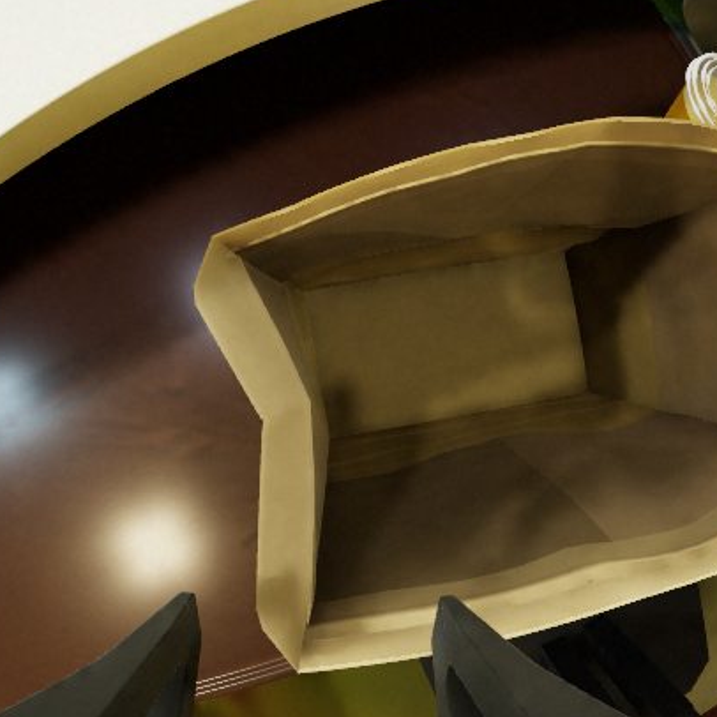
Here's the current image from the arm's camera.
In camera coordinates, the brown paper bag seen at x=516, y=341 has a depth of 39.2 cm.
In camera coordinates, the surface at x=338, y=274 has a depth of 34.1 cm.
In camera coordinates, the surface at x=124, y=509 has a depth of 38.5 cm.
In camera coordinates, the surface at x=152, y=498 has a depth of 38.6 cm.
In camera coordinates, the surface at x=513, y=613 has a depth of 14.0 cm.
In camera coordinates, the surface at x=191, y=378 has a depth of 38.8 cm.
The distance between the lens and the surface at x=18, y=329 is 38.8 cm.
The surface at x=490, y=537 lies at roughly 18.7 cm from the camera.
